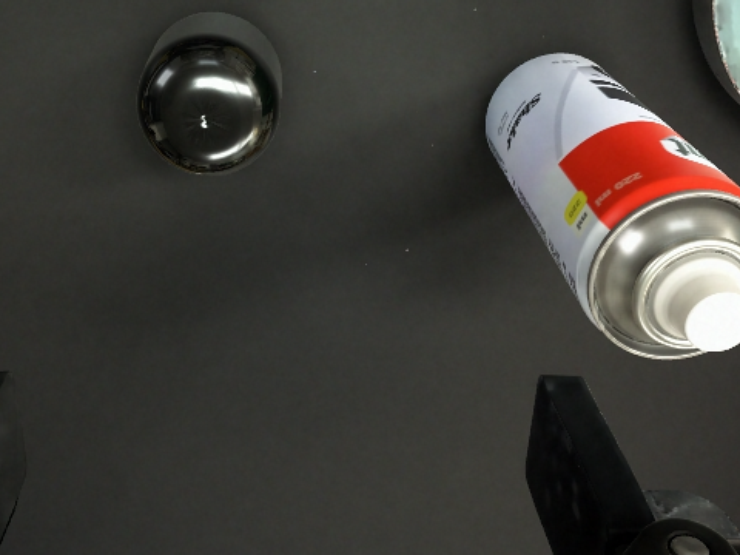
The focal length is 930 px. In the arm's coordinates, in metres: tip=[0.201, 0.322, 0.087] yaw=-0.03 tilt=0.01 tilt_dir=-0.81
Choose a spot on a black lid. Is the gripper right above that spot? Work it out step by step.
Black lid: at (202, 68)
Spot straight below the gripper: (278, 90)
Error right in the picture ≈ -0.025 m
Error up in the picture ≈ 0.011 m
Picture right, in the arm's axes = (cos(yaw), sin(yaw)) = (cos(-0.03), sin(-0.03)) = (1.000, -0.030)
Picture up, in the arm's axes = (-sin(yaw), cos(yaw)) = (0.030, 1.000)
Move = error right * picture right + error up * picture up = -0.025 * (1.000, -0.030) + 0.011 * (0.030, 1.000) = (-0.025, 0.012) m
Goal = tip + move = (0.201, 0.322) + (-0.025, 0.012) = (0.176, 0.334) m
Length of the move = sqrt((-0.025)^2 + 0.012^2) = 0.028 m
Lined up (within 0.02 m)? 0.028 >= 0.02, so no
